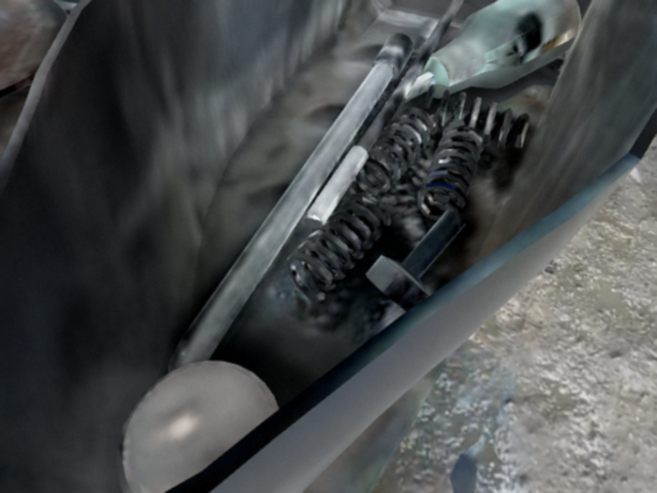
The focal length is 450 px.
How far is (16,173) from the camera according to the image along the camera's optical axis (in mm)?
68

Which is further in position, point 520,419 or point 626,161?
point 520,419

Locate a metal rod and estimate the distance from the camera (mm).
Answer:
[338, 186], 150 mm

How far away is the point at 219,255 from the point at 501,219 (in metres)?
0.104

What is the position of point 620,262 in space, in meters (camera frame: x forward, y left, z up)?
(1.094, -0.705, -0.038)

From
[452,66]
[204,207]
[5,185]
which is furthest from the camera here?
[452,66]

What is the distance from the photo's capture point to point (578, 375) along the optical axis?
94.1 cm

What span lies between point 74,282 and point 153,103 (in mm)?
66

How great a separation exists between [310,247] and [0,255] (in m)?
0.088

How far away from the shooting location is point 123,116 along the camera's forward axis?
0.378 feet

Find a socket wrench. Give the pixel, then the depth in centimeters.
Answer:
(203, 333), 13.0 centimeters

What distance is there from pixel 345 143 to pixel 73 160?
0.111 meters

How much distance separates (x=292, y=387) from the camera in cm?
13.1

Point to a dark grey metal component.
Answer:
(396, 283)

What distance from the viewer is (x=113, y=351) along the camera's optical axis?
3.94 inches

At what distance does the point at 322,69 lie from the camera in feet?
0.720

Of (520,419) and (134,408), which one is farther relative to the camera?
(520,419)

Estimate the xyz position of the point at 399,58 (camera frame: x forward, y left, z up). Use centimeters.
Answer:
(20.8, -3.3, 8.7)

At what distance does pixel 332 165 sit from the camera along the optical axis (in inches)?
6.85

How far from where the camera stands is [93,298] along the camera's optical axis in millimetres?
91
